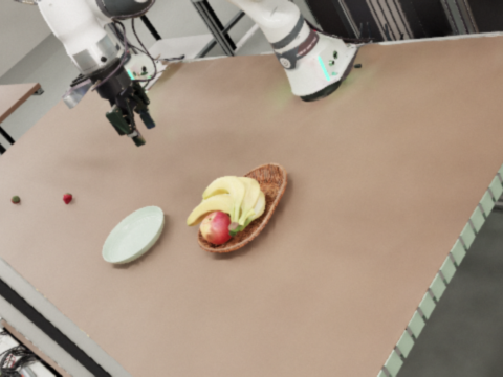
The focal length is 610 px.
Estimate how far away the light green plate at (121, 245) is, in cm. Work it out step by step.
Actual size ≈ 19.5 cm
Opposite edges: (108, 261), (160, 209)
Size in pixels = sqrt((160 - 108)^2 + (261 - 209)^2) = 74 px
Distance = focal length * actual size / size in pixels = 610 * 19.5 / 74 = 160.7 cm
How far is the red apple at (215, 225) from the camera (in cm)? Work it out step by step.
Actual size ≈ 7.4 cm
Opposite edges: (215, 211), (215, 244)
Size in pixels = 244 - 211 = 33 px
Distance = focal length * actual size / size in pixels = 610 * 7.4 / 33 = 136.8 cm
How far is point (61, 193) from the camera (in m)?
2.187
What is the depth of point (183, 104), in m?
2.191
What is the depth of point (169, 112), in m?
2.205
